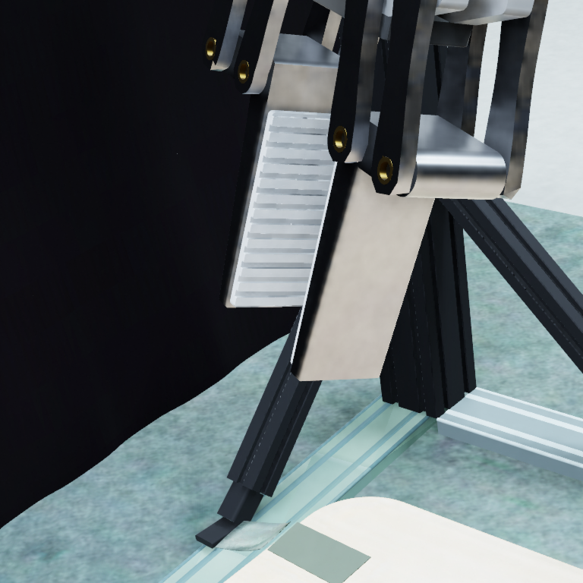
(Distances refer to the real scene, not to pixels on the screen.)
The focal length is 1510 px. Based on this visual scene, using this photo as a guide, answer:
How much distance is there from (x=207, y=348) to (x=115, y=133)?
0.992 ft

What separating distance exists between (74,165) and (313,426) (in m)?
0.413

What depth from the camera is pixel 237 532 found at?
61.8cm

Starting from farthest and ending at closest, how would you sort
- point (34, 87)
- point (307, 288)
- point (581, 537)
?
point (34, 87)
point (581, 537)
point (307, 288)

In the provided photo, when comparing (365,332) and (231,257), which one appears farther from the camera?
(231,257)

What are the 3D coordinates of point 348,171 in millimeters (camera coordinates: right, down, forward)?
(13, -27, 344)

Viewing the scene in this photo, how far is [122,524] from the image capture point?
165.1 centimetres

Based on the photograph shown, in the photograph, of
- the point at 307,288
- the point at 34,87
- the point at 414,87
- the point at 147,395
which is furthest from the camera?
the point at 147,395

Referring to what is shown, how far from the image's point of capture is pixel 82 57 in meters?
1.701

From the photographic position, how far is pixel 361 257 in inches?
13.93

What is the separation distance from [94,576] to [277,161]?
1.250 metres

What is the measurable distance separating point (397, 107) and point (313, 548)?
0.293 metres

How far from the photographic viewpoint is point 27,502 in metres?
1.702

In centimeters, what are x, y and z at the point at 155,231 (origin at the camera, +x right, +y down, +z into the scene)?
(-16.3, -7.3, 181.7)

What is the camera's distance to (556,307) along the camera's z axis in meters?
1.563

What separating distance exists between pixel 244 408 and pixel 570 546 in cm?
48.2

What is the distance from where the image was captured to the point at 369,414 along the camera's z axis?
1.759m

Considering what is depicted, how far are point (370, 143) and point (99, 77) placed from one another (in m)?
1.426

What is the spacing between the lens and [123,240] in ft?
5.856

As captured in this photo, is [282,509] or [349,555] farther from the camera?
[282,509]

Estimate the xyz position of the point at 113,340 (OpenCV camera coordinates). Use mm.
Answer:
(-211, 58, 1786)

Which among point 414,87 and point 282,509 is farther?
point 282,509

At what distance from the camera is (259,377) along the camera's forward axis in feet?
6.241
